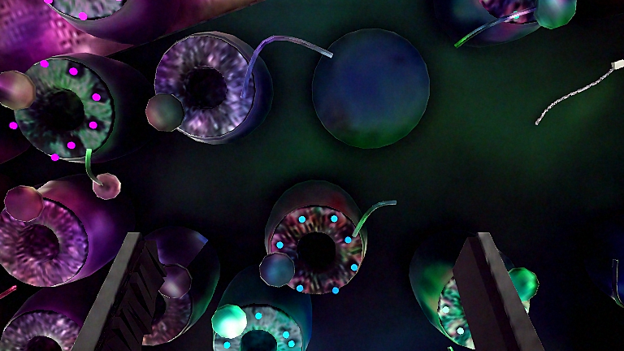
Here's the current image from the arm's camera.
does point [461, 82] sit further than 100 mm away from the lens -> yes
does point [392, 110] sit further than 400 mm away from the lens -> no
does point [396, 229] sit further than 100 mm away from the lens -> yes
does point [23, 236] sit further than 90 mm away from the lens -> yes
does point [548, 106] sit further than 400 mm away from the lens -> no
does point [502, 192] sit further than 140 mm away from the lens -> yes
